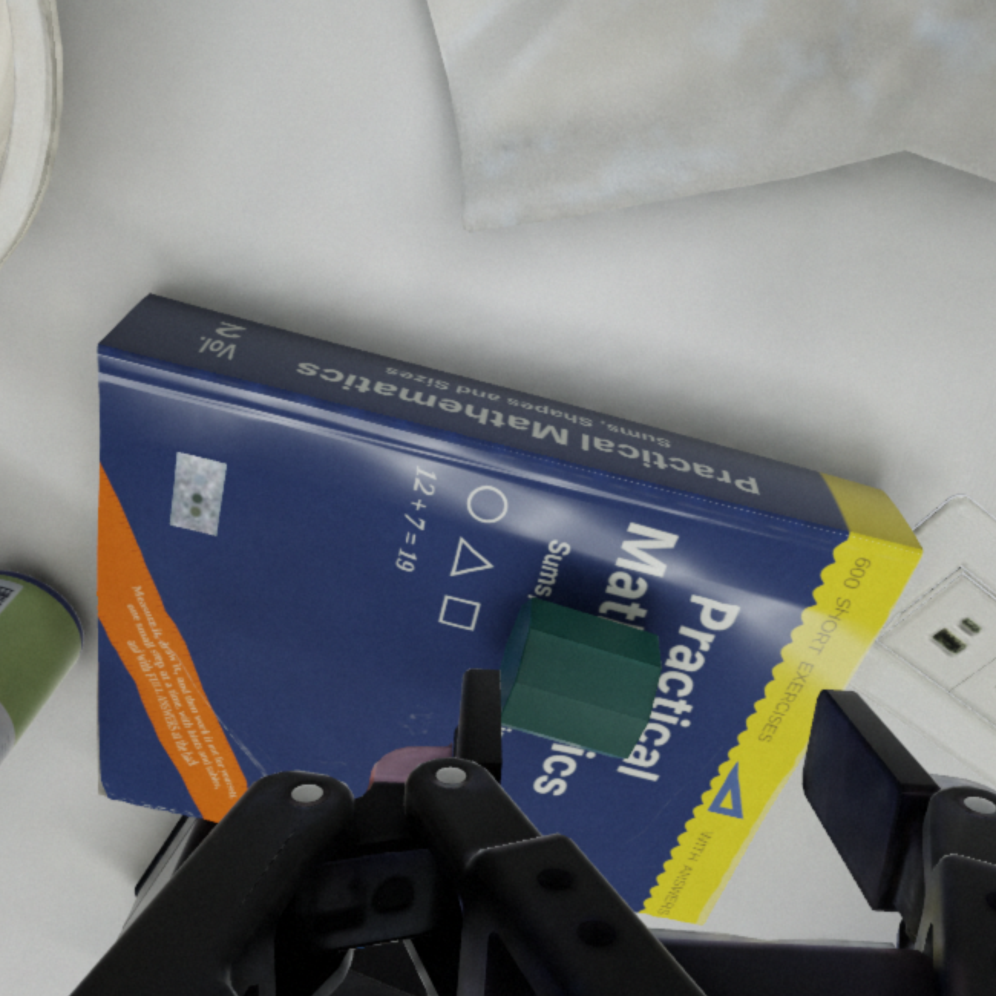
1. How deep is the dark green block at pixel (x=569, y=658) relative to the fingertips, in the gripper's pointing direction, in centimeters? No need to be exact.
Approximately 8 centimeters
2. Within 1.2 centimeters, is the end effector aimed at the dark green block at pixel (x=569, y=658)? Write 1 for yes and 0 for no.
0
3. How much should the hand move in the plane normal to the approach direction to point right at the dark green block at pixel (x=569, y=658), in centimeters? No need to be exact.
Left: 1 centimeter / down: 2 centimeters
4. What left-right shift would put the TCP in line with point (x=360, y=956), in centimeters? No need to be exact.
Left: 9 centimeters
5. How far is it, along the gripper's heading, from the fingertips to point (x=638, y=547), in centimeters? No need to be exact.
Approximately 10 centimeters
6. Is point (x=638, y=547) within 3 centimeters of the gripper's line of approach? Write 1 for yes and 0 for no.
1
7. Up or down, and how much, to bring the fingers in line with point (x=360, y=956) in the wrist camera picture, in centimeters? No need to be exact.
Down: 18 centimeters
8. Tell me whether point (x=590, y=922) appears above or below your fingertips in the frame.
Below
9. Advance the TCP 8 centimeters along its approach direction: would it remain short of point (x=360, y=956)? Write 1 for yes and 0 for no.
1
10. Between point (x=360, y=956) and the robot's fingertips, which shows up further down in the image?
Point (x=360, y=956)
